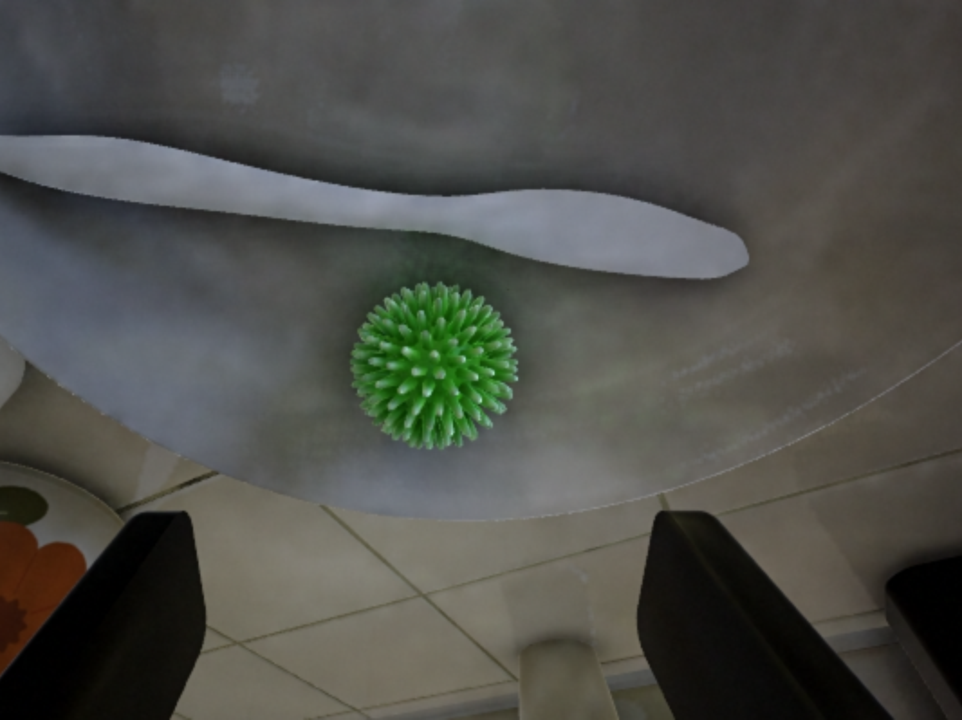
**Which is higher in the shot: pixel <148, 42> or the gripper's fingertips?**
Pixel <148, 42> is higher in the shot.

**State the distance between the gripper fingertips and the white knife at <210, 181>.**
About 7.4 centimetres from the white knife.

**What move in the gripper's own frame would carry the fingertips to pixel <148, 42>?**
Travel 4.9 centimetres left, 7.3 centimetres up and 4.6 centimetres forward.

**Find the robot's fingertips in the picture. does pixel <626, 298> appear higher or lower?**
Pixel <626, 298> is higher in the picture.

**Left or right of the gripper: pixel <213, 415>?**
Confirmed: left.

